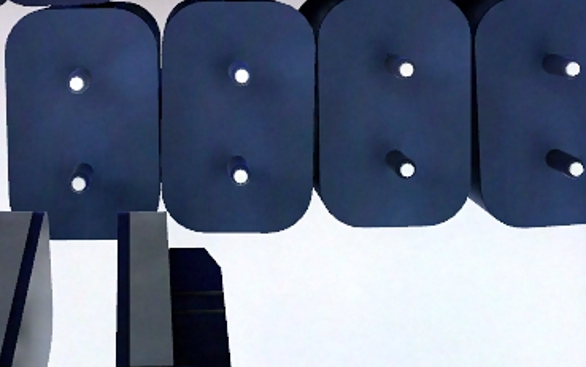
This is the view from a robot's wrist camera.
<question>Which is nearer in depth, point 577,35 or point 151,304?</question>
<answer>Point 151,304</answer>
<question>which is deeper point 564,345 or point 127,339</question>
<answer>Point 564,345</answer>
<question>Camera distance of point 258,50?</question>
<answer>0.220m</answer>
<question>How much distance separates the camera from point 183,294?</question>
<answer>0.181m</answer>
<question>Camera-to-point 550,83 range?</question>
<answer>0.225m</answer>
